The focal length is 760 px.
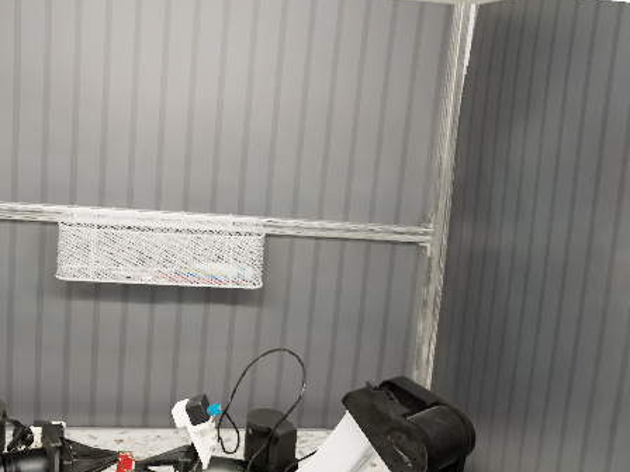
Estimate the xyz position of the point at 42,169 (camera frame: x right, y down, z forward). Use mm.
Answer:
(-537, -132, 1473)

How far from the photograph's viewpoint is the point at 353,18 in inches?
59.57

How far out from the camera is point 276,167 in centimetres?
156.2

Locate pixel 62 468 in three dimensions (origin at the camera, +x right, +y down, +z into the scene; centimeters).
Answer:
(-33.6, 30.9, 101.1)

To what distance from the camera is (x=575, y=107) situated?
1.119 m

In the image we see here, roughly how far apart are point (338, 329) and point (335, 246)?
0.622 feet

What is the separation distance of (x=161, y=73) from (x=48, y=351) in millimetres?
624

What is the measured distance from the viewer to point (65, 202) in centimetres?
149.8

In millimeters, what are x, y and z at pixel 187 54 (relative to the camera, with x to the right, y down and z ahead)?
(-249, -357, 1469)

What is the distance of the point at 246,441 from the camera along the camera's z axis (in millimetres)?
1046

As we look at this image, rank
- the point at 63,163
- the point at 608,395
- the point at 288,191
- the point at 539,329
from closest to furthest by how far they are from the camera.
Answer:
1. the point at 608,395
2. the point at 539,329
3. the point at 63,163
4. the point at 288,191

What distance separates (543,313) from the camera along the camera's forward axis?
1.216 metres

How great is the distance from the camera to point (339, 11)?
1.503 m

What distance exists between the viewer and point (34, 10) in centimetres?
139.5

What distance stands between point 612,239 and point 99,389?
3.538 feet

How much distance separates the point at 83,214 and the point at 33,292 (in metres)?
0.204

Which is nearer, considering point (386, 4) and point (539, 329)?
point (539, 329)

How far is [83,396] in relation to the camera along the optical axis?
1609 millimetres

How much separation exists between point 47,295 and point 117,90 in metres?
0.446

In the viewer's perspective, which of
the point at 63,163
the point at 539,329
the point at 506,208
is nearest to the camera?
the point at 539,329

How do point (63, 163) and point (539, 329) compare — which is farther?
point (63, 163)

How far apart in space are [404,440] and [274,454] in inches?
9.94

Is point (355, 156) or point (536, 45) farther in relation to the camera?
point (355, 156)
